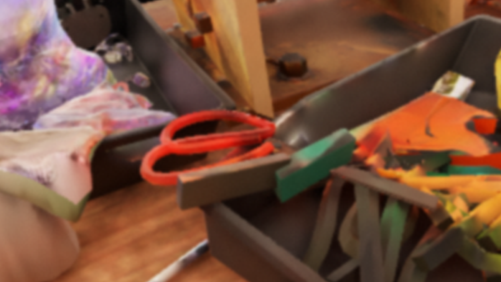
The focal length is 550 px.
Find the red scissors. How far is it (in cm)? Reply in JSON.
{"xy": [154, 178], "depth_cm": 34.2}
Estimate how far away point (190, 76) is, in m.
0.49
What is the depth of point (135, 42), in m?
0.67
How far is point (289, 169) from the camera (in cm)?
33.3
